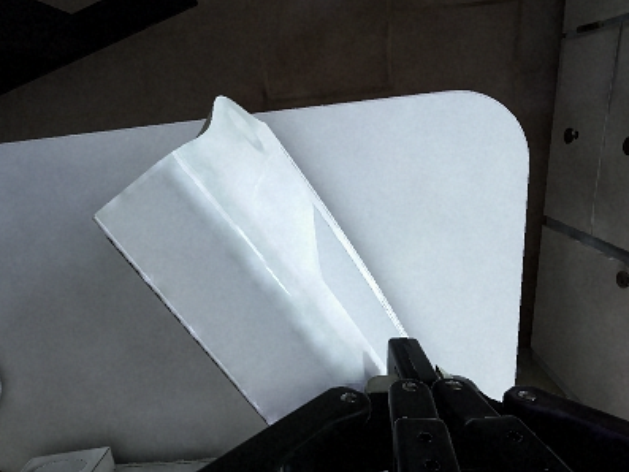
**Ranking the spot at x=566, y=379 and the spot at x=260, y=263 by distance from the camera, which comes out farther?
(A) the spot at x=566, y=379
(B) the spot at x=260, y=263**
(A) the spot at x=566, y=379

**between the spot at x=2, y=149 and the spot at x=545, y=10 which is further from camera
(A) the spot at x=2, y=149
(B) the spot at x=545, y=10**
(B) the spot at x=545, y=10

**Which one is closer up, the spot at x=268, y=102 or the spot at x=94, y=273?
(A) the spot at x=268, y=102
(B) the spot at x=94, y=273**
(B) the spot at x=94, y=273

**What's the spatial distance between the spot at x=260, y=263 and the spot at x=268, y=102?
(A) 59.5 inches
(B) 84.5 inches
(C) 41.9 inches**
(C) 41.9 inches

**how far is it the spot at x=94, y=273 to the spot at x=566, y=379
(A) 81.7 inches
(B) 45.0 inches**
(B) 45.0 inches

